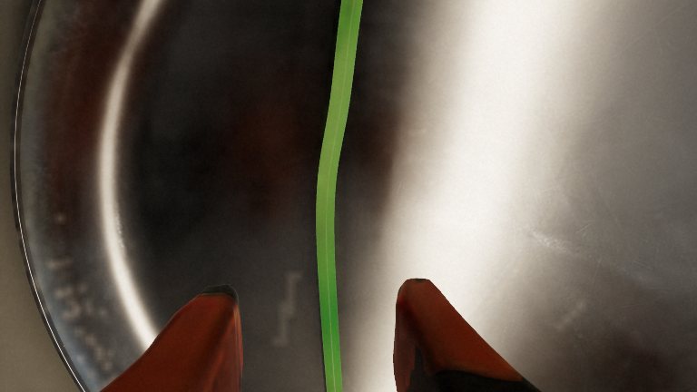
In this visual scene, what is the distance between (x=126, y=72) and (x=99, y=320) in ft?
0.230

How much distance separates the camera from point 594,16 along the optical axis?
0.130 metres

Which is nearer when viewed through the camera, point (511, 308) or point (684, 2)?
point (684, 2)

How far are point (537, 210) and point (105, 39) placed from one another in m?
0.117

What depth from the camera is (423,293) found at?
11.0cm

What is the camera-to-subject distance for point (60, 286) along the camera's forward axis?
0.144 m

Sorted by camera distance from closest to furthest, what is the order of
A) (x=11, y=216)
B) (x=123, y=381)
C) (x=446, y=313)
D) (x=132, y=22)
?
(x=123, y=381) < (x=446, y=313) < (x=132, y=22) < (x=11, y=216)

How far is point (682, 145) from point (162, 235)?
140 mm

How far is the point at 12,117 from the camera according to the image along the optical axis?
122 millimetres

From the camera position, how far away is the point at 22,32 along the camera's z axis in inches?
5.14

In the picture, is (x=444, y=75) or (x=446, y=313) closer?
(x=446, y=313)

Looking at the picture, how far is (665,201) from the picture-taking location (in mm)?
149

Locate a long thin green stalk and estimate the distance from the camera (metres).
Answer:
[328, 181], 0.139 metres

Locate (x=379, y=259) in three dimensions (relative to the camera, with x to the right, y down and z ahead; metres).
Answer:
(0.009, 0.018, 0.155)

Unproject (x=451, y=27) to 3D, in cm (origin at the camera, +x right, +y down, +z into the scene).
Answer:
(2.4, -4.0, 13.0)

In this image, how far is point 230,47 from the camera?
0.131m

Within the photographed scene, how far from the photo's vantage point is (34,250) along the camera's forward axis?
5.38 inches

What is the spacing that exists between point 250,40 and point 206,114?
0.022 metres
